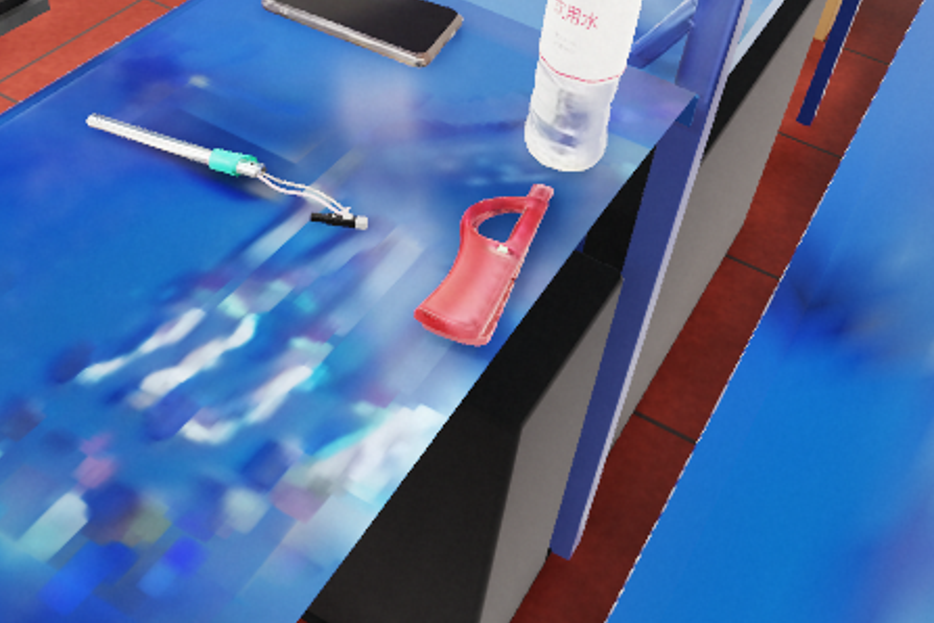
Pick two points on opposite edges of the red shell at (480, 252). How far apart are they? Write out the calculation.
Actual size ≈ 4.1 cm
Edges: (459, 242), (515, 270)
Size in the image = √((515 − 459)² + (270 − 242)²) = 63 px
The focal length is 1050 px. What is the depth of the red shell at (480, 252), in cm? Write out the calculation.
Depth = focal length × actual size ÷ size in the image = 1050 × 4.1 ÷ 63 = 68.3 cm
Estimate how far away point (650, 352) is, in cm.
142.0
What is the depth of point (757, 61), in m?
1.26
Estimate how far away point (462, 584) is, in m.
1.03
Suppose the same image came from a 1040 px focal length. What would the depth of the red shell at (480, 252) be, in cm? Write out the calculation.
Depth = focal length × actual size ÷ size in the image = 1040 × 4.1 ÷ 63 = 67.7 cm
